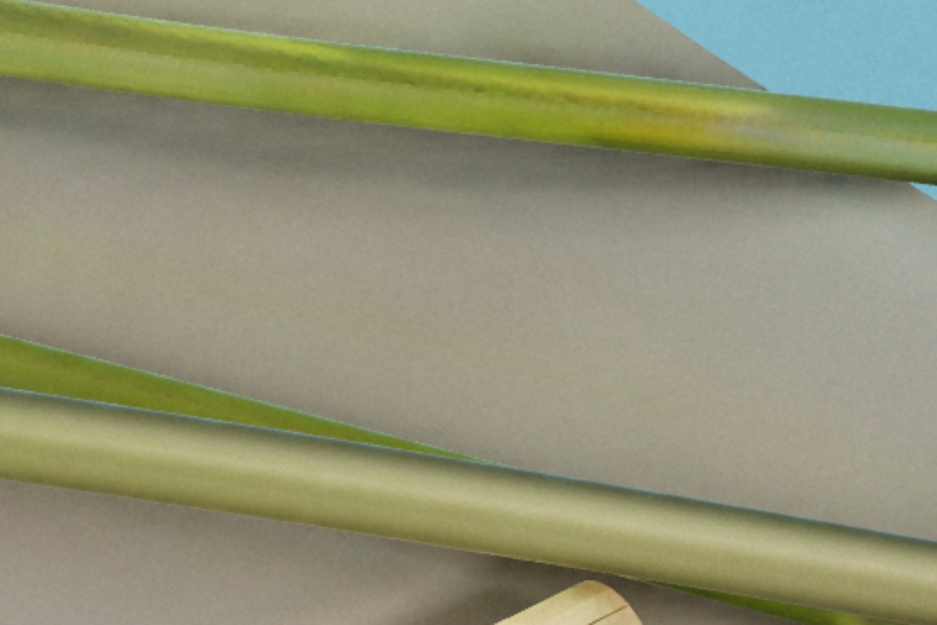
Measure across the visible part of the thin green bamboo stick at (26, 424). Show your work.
Actual span ≈ 1.3 cm
Edges: (18, 481), (31, 391)
Span in the image = √((31 − 18)² + (481 − 391)²) = 91 px
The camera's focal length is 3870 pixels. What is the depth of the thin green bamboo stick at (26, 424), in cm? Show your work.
Distance = focal length × actual span / span in the image = 3870 × 1.3 / 91 = 55.3 cm
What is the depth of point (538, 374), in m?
0.622
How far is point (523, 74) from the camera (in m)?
0.629
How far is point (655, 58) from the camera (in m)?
0.650
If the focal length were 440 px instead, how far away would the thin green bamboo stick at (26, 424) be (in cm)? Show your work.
Distance = focal length × actual span / span in the image = 440 × 1.3 / 91 = 6.3 cm
